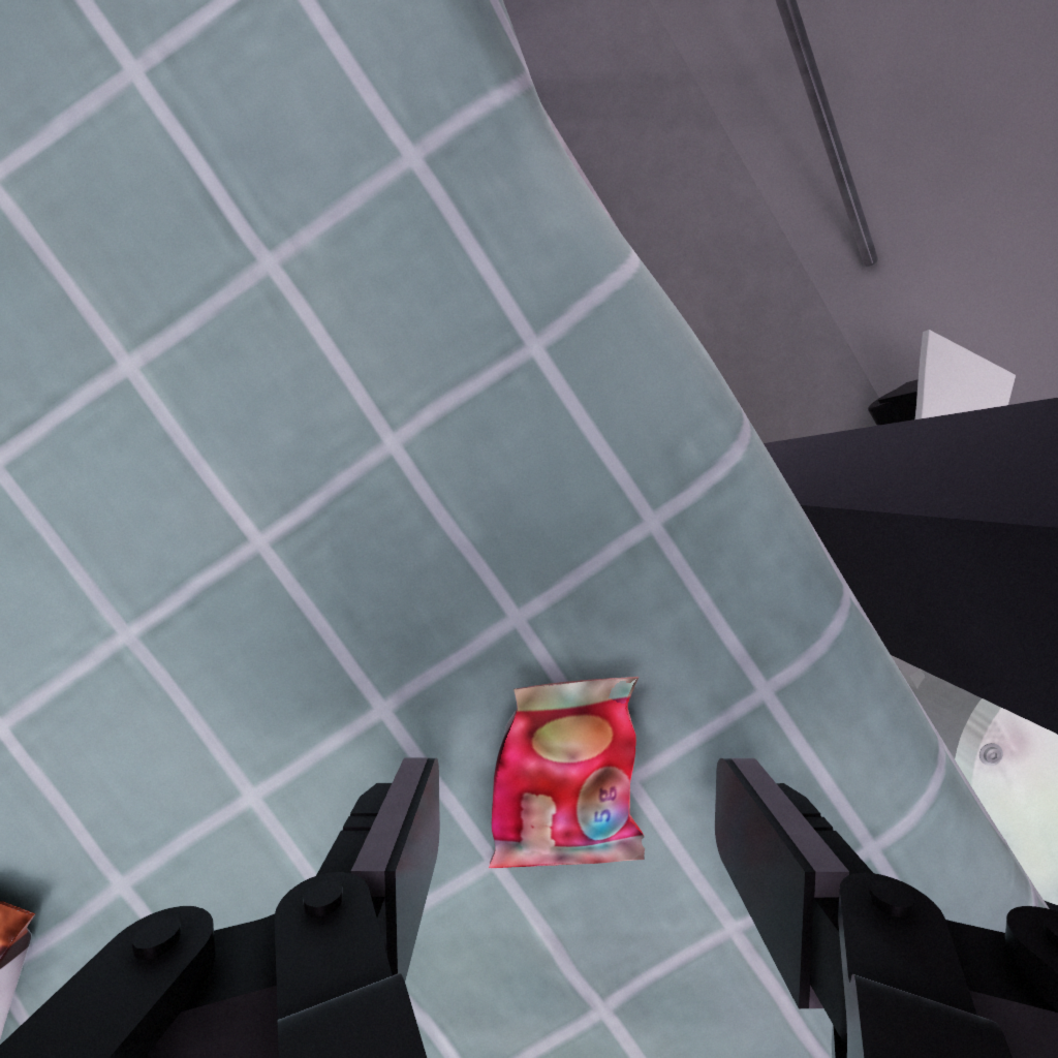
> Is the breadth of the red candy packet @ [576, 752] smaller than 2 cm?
No
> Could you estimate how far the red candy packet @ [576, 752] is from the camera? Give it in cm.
Its depth is about 12.3 cm.
